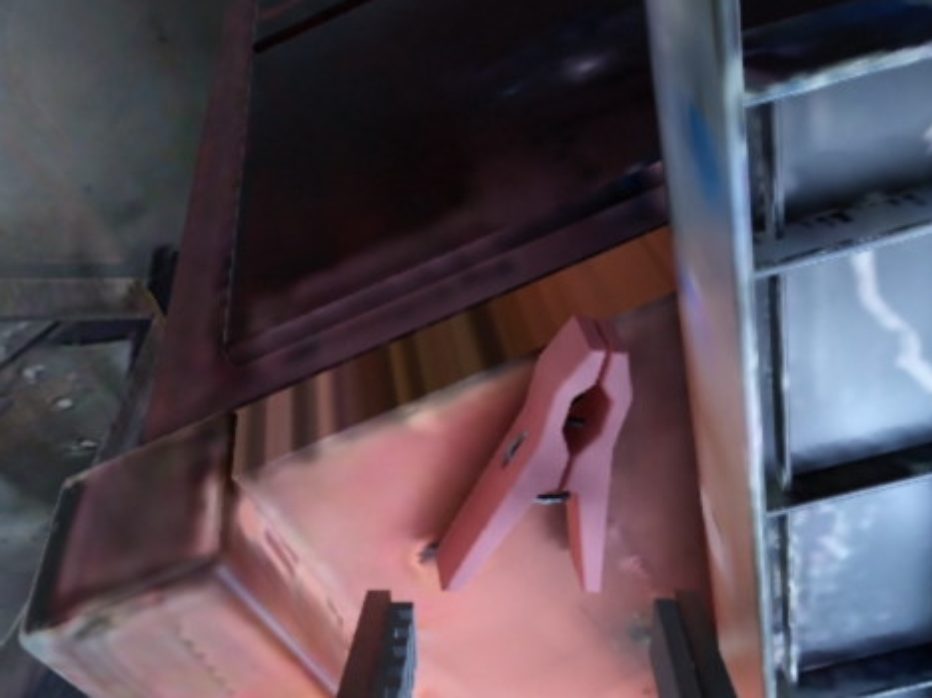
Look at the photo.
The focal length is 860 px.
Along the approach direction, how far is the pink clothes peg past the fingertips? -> 0.010 m.
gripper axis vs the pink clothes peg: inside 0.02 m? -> No.
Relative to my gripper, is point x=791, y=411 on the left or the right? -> Right.
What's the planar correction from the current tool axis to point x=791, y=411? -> Right: 0.043 m, then up: 0.027 m.
